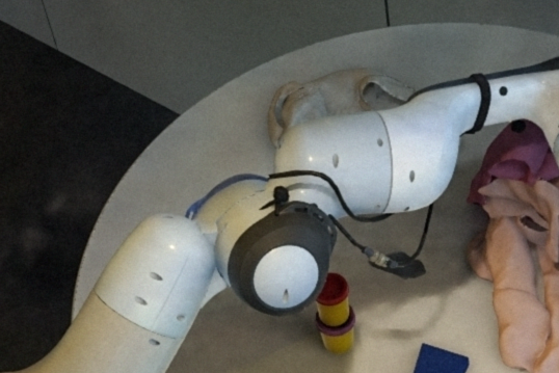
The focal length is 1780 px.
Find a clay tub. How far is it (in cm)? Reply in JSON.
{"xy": [334, 339], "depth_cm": 215.5}
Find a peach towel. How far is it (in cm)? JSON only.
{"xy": [506, 252], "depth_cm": 220.9}
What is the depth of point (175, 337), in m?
1.85
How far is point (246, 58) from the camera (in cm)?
357.4
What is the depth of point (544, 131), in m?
2.02
